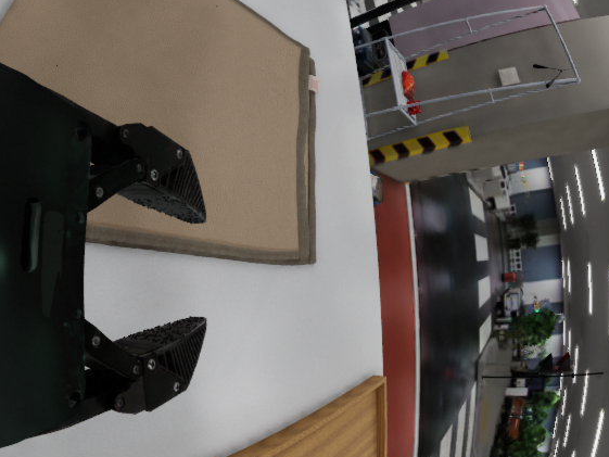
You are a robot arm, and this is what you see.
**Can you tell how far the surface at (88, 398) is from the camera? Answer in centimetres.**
The depth is 8 centimetres.

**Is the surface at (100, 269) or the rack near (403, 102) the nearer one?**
The surface at (100, 269) sits closer.

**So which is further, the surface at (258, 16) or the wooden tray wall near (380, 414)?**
I'd go with the wooden tray wall near (380, 414).

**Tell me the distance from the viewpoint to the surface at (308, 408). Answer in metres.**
Roughly 0.38 metres.

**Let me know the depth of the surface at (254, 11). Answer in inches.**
15 inches.

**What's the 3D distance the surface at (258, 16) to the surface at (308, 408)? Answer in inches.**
Around 21 inches.

